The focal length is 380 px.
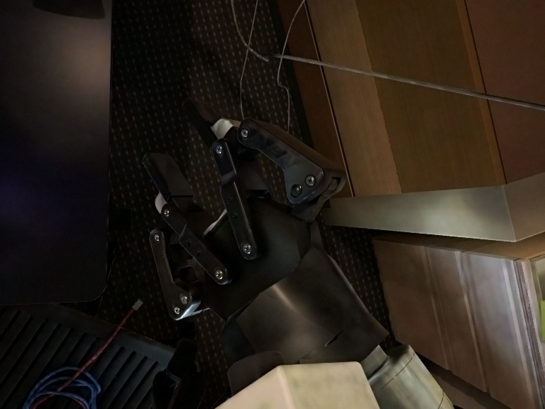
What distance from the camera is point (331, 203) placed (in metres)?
1.27

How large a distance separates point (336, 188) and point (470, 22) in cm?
56.1

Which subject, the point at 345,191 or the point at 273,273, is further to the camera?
the point at 345,191

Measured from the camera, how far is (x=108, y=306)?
1.16 meters

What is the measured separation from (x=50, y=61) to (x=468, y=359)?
1146mm

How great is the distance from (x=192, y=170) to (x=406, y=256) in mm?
740

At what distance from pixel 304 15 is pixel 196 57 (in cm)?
39.5

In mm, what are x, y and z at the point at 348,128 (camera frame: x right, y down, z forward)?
(203, -202, 1013)

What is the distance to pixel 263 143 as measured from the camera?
195mm

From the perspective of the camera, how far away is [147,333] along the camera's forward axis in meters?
1.19

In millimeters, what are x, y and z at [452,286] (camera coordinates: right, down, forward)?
(480, 219, 1014)

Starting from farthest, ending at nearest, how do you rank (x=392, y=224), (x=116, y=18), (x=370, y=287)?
1. (x=370, y=287)
2. (x=116, y=18)
3. (x=392, y=224)

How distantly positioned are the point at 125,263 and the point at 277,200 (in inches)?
21.05

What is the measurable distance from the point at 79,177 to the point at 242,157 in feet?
1.30

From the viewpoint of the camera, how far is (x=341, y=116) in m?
1.03

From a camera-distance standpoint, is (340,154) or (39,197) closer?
(39,197)

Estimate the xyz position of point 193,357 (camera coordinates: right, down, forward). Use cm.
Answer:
(-15.2, 29.4, 73.0)

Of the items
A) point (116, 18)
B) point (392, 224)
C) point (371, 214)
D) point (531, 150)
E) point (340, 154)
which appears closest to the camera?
point (531, 150)

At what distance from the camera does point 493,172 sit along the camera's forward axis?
0.61 meters

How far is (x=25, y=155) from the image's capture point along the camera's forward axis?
0.51 metres

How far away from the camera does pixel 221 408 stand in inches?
4.10

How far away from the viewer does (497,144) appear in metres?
0.60

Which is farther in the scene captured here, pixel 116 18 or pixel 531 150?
pixel 116 18
